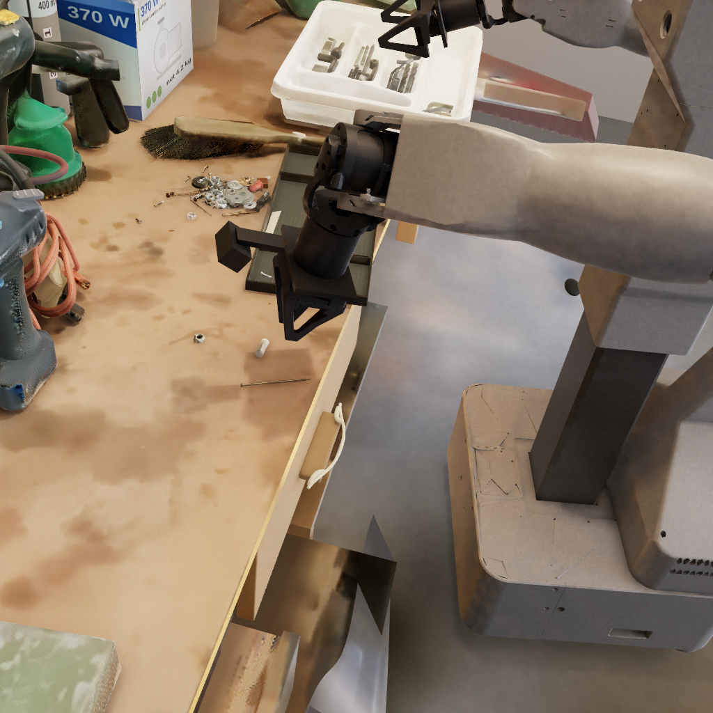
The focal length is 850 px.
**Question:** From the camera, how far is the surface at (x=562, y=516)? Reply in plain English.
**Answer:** Roughly 5.3 ft.

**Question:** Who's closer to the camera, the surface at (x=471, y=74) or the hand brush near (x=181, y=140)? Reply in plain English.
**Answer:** Closer: the hand brush near (x=181, y=140)

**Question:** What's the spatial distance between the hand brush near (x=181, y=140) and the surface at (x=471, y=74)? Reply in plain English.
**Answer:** That's roughly 1.7 ft.

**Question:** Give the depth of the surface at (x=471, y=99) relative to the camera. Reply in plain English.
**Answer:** Looks like 4.5 ft.

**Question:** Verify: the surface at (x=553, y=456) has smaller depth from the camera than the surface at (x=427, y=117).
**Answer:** No.

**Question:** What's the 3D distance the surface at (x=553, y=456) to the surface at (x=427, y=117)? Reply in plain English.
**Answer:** roughly 3.2 ft

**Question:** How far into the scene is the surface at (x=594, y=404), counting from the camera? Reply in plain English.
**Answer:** That's 4.8 ft.

